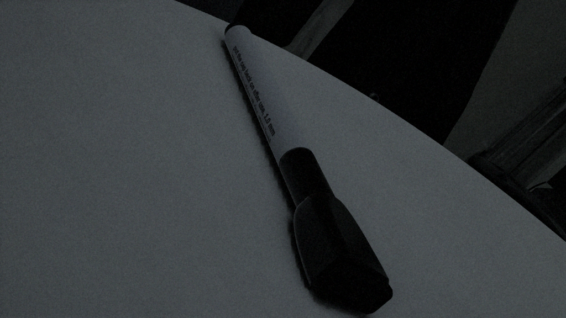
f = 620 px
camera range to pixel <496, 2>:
55.0 cm
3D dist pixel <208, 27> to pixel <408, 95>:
41.8 cm
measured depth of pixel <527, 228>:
33.1 cm
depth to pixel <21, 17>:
14.2 cm
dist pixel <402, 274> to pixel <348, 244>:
4.7 cm
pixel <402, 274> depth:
17.6 cm
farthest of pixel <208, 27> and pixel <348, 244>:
pixel <208, 27>
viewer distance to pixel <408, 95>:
61.6 cm
